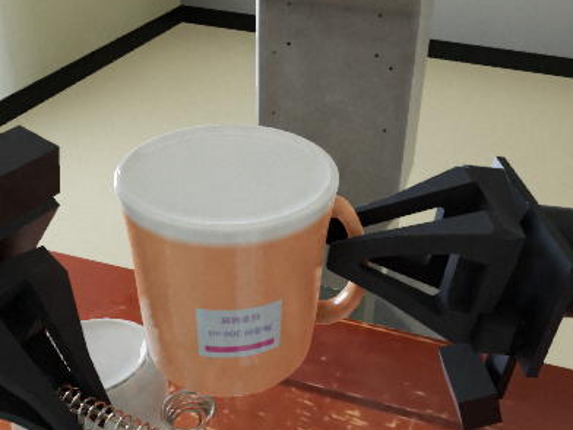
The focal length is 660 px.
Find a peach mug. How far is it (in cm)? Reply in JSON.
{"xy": [259, 243], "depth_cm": 26.2}
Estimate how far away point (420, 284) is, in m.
1.25
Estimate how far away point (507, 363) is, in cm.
36.2
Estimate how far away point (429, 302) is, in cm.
32.6
